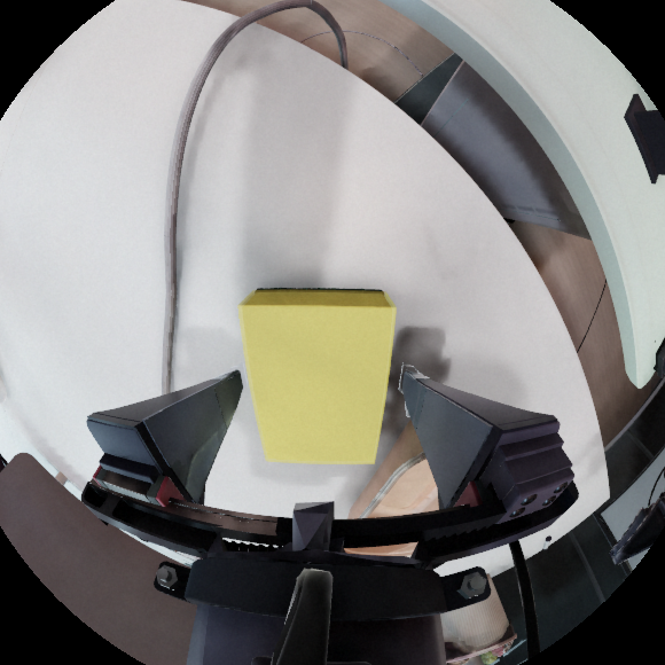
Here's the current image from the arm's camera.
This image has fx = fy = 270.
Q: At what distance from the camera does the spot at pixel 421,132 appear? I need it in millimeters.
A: 108 millimeters
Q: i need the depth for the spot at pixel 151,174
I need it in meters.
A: 0.114 meters
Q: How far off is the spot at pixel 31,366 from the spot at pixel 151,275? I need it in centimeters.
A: 26.6 centimeters
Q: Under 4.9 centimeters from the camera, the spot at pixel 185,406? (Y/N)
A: N
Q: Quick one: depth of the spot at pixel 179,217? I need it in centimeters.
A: 12.6 centimeters
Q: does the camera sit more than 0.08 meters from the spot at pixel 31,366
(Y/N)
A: Y
